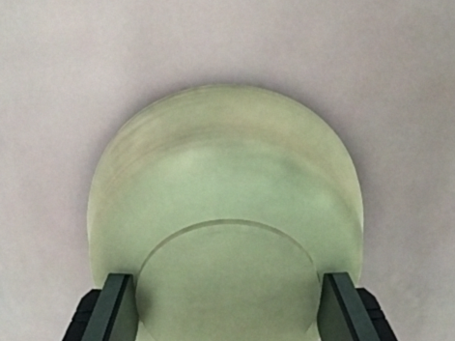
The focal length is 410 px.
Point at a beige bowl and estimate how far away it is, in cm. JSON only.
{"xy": [253, 241], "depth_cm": 11.0}
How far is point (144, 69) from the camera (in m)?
0.15
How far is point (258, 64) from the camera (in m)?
0.15
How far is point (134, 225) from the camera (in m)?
0.12
